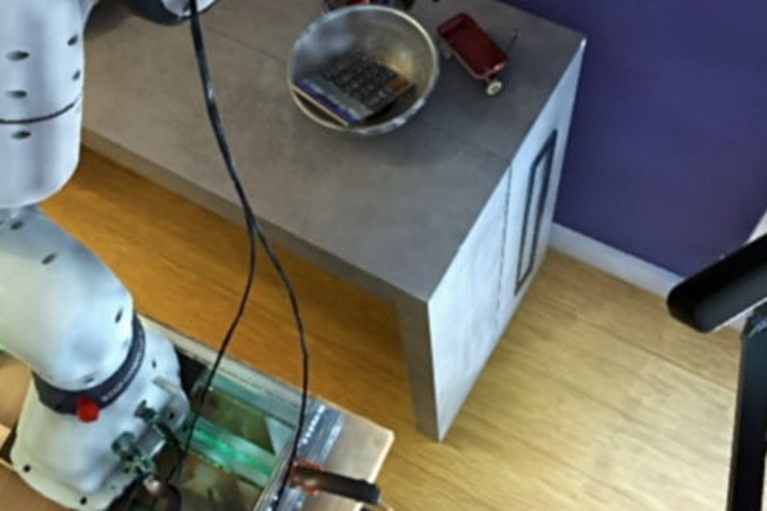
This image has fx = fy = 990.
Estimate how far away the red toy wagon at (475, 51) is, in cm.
136.6
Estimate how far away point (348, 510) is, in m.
1.112
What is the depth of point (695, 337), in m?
1.911
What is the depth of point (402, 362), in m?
1.978
